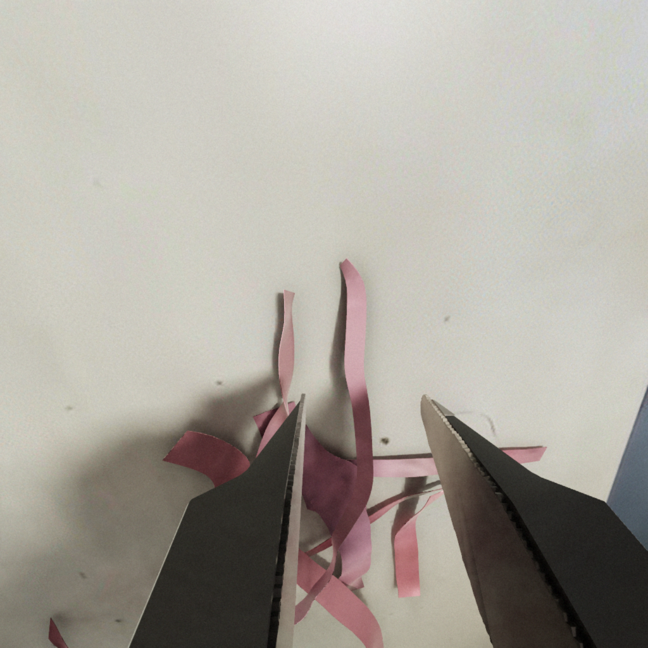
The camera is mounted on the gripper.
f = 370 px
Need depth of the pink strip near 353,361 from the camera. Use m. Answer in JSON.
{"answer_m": 0.100}

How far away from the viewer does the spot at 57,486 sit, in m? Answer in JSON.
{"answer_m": 0.126}

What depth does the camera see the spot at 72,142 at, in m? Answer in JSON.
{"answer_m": 0.082}

